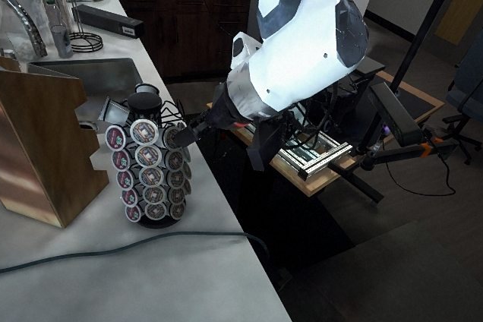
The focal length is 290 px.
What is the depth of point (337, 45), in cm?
31.3
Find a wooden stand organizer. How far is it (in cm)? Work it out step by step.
Location: (48, 159)
Edges: (39, 66), (39, 220)
Size in the image = 220 - 66 = 154 px
True size ≈ 35.5 cm
Depth = focal length · true size / size in the image = 290 · 35.5 / 154 = 66.9 cm
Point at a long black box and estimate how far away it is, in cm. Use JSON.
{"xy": [127, 30], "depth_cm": 152.3}
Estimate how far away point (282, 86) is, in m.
0.363
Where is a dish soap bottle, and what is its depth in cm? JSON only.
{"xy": [55, 20], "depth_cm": 119.7}
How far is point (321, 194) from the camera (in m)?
2.209
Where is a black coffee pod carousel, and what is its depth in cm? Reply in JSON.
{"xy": [144, 99], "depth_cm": 58.3}
